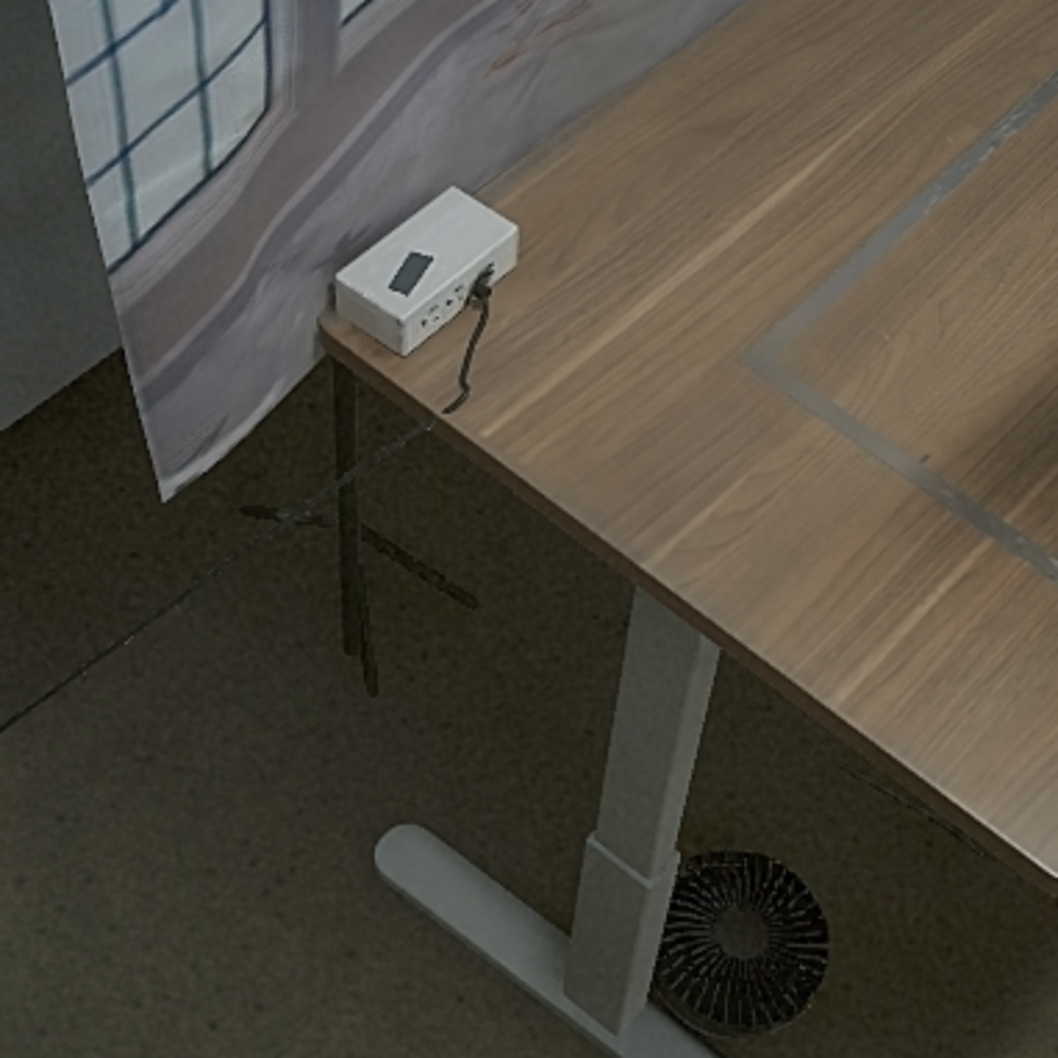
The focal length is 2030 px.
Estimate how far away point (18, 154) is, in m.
2.298
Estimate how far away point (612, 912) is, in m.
1.962
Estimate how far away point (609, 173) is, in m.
1.736
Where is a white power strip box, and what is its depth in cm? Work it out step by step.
Location: (412, 267)
Edges: (356, 327), (495, 214)
Apparent span = √((495 − 356)² + (327 − 214)²) = 179 px
Physical span ≈ 14.6 cm
Depth = focal length × physical span / apparent span = 2030 × 14.6 / 179 = 165.6 cm
